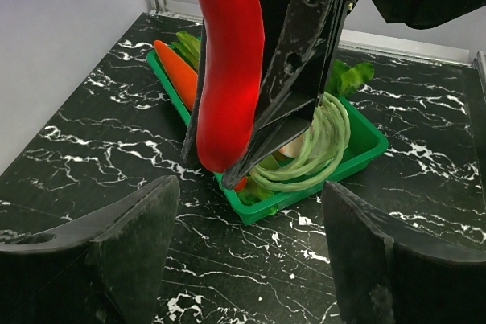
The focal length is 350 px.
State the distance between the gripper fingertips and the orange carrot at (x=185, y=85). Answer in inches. approx. 16.5 inches
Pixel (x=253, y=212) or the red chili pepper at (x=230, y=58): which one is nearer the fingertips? the red chili pepper at (x=230, y=58)
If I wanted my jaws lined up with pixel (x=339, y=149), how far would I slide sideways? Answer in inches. right by 4.4 inches
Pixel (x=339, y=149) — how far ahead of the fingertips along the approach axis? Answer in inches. approx. 8.2 inches
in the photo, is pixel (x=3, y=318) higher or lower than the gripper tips lower
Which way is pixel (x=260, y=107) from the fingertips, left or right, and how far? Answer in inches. right by 0.2 inches
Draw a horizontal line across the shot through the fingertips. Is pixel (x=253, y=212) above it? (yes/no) no
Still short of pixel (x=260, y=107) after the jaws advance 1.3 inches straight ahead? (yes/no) yes
